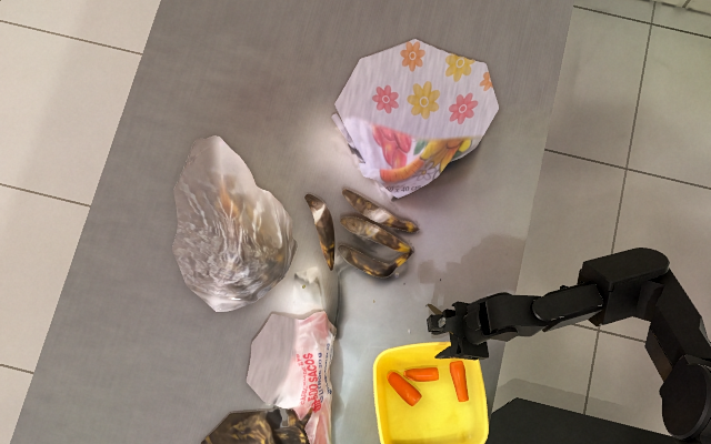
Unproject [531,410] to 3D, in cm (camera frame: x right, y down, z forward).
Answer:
(47.5, 50.8, 256.8)

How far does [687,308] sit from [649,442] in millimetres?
1007

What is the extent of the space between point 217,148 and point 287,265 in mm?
291

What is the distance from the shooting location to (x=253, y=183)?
1.97 m

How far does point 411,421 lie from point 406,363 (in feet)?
0.37

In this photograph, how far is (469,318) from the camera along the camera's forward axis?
1.70 meters

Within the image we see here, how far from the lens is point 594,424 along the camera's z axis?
2.56 m

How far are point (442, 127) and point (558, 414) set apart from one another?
98.3cm

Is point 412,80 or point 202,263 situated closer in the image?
point 202,263

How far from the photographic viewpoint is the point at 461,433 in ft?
6.09

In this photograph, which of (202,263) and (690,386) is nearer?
(690,386)

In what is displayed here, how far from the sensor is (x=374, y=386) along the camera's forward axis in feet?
5.85

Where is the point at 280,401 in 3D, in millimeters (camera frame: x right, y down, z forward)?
(-144, 345, 1831)

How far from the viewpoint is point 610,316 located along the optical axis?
1.74m

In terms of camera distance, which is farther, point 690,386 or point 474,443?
point 474,443

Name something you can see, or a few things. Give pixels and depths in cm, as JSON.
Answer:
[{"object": "white fruit print sheet", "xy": [399, 110], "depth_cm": 201.5}, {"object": "orange carrot", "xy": [426, 375], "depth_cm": 186.1}, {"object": "crumpled plastic bag", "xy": [253, 253], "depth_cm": 188.6}, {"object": "single dark banana", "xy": [327, 231], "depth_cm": 193.2}]

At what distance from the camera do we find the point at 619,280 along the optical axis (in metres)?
1.71

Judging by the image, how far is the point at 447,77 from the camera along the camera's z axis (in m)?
2.05
